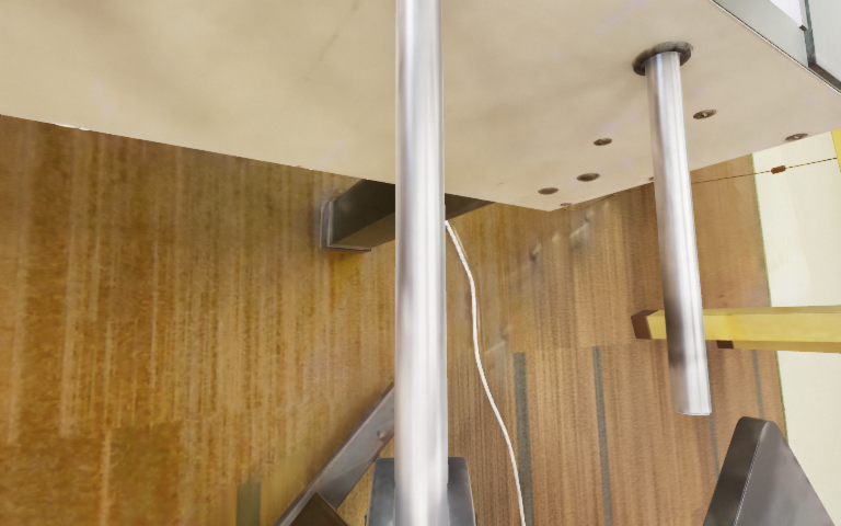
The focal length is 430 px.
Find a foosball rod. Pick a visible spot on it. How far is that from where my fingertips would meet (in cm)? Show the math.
Where the fingertips would meet: at (421, 483), depth ≈ 13.8 cm
Foosball rod: at (674, 270), depth ≈ 20.4 cm
Forward = object depth − fingertip depth = 20.4 − 13.8 = 6.6 cm
Right of the fingertips ≈ 12.1 cm
Down from the fingertips ≈ -6.8 cm
Total distance = √(forward² + right² + down²) = √(6.6² + 12.1² + (-6.8)²) = 15.4 cm
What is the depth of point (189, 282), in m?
0.827
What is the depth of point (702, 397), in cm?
19.4
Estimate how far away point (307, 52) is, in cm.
21.9
